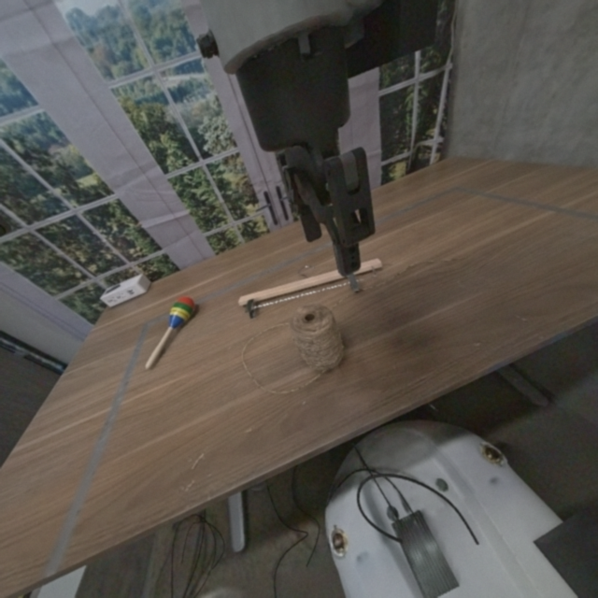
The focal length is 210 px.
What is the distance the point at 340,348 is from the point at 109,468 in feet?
1.357

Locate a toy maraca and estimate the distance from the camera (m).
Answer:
[177, 311], 0.534 m

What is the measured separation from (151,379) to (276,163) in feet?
2.309

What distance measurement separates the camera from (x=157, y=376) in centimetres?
45.1

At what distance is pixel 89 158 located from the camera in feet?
1.831

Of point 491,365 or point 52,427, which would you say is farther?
point 52,427

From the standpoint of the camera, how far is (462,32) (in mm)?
682

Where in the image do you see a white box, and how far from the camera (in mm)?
(121, 294), 735 mm

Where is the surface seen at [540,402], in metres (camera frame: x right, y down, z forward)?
(0.995, 0.425, 0.872)

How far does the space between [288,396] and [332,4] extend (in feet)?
1.263

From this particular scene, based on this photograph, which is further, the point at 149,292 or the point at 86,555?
the point at 149,292

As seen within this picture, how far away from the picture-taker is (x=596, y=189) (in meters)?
0.481

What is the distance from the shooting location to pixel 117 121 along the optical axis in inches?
21.10

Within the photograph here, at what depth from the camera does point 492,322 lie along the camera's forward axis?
33.0 centimetres

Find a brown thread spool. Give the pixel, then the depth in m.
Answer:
[311,325], 0.295 m

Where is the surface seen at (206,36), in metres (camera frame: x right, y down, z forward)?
(-0.055, -0.154, 0.124)

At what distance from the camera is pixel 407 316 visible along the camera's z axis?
382 mm

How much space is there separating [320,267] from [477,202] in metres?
0.466

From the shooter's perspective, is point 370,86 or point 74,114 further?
point 370,86

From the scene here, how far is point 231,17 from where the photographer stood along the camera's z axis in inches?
4.32

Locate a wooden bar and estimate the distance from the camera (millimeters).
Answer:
(373, 264), 480 millimeters
